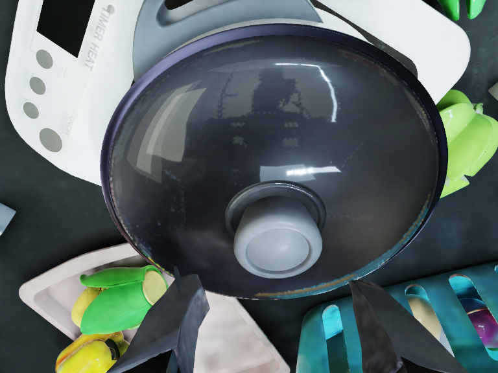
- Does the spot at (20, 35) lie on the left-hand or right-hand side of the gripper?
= left
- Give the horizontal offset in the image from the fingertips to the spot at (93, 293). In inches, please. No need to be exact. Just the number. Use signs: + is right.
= -5
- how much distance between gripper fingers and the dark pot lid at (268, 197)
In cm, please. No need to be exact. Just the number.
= 2
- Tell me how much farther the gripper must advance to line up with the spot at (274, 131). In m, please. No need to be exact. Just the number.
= 0.02
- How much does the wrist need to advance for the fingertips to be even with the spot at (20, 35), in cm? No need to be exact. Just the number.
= 10
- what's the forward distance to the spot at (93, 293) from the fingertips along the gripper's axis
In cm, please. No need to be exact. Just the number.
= 10
